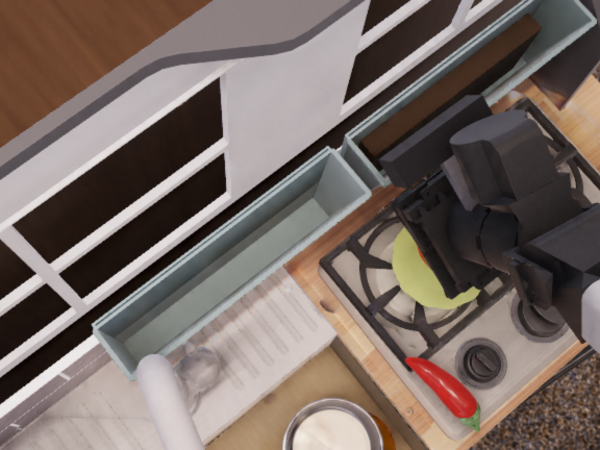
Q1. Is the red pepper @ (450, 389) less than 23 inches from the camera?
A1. No.

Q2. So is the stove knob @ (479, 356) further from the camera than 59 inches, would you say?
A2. No.

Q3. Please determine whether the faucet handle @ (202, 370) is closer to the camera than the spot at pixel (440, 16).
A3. Yes.

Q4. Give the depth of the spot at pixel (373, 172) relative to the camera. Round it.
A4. Approx. 30 inches.

